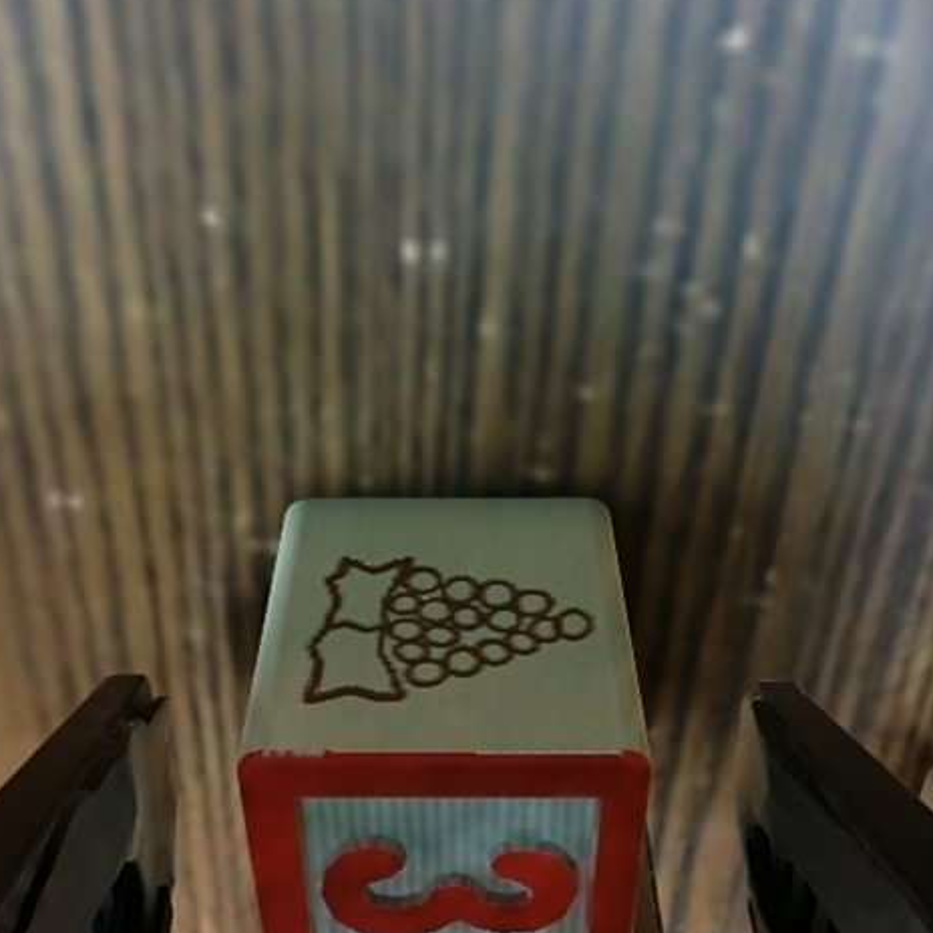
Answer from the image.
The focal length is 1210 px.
### Which way and how far, horizontally and vertically, to line the fingers up with the point at (871, 519) in inches? Answer in JSON. Count left and down as positive.
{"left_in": -1.5, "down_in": -0.6}

### Which way and how far, horizontally and vertically, to line the fingers up with the point at (638, 562) in inches? Answer in JSON. Count left and down as positive.
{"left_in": -0.7, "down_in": -0.4}

### Which way and how far, horizontally and vertically, to line the fingers up with the point at (803, 242) in inches? Answer in JSON. Positive means left and down.
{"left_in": -1.1, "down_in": -1.7}

